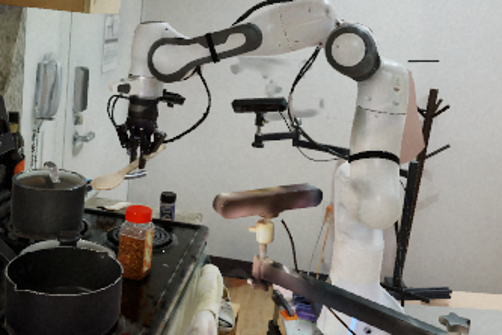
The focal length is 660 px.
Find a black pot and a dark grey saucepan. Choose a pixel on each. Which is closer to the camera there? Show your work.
Black pot: pixel (83, 302), depth ≈ 108.6 cm
Dark grey saucepan: pixel (55, 219), depth ≈ 154.0 cm
Depths: 108.6 < 154.0
Answer: black pot
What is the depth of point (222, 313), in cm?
214.3
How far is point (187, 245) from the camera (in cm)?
161.1
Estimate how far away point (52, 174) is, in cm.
157.4
